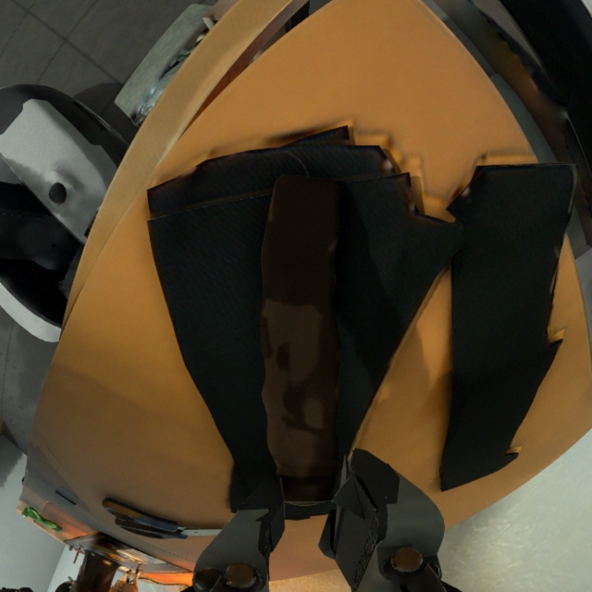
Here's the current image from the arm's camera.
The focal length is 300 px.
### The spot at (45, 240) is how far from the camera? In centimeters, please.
Its depth is about 58.7 cm.

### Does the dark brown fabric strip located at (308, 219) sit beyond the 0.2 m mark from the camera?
No.

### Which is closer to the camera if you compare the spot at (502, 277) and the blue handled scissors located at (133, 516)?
Should be the spot at (502, 277).

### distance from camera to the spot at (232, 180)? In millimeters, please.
The depth is 100 mm.

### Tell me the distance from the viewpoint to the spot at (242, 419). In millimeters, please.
Around 145 mm.

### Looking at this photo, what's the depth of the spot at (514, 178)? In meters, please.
Depth: 0.096 m.

